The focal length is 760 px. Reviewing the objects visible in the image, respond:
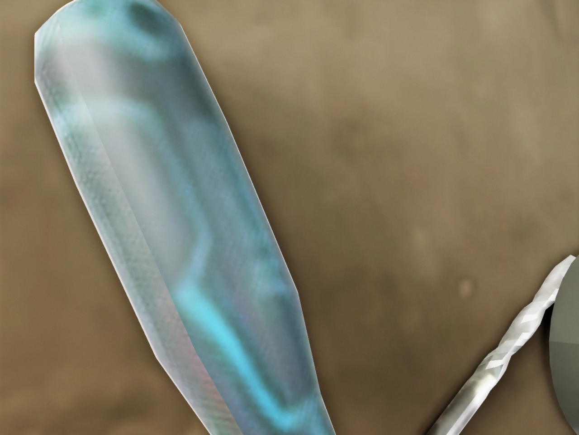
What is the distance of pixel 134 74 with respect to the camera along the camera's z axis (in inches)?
4.88

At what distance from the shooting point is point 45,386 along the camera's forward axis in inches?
5.45

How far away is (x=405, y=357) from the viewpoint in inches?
7.05

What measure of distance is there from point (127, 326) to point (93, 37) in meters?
0.056

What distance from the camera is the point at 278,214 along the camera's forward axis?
0.545 ft

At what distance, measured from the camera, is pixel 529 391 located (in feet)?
0.648

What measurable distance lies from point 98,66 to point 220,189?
0.028m

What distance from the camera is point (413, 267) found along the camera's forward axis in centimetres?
18.3

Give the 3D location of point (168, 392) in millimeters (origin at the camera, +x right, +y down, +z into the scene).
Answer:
(-24, 34, 150)

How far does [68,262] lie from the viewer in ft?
0.469

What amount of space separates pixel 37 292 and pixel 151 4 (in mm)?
56

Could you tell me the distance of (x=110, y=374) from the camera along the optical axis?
0.474 feet

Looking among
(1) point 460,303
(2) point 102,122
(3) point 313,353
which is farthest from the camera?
(1) point 460,303

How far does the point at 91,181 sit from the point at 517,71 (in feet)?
0.425

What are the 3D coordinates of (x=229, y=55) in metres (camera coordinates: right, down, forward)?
(-0.013, -0.035, 0.164)

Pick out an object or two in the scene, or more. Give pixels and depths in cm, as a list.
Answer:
- long blue-grey screwdriver (158,103): 12.5 cm

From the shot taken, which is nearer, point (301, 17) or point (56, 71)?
point (56, 71)

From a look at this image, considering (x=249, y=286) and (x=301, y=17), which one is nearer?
(x=249, y=286)
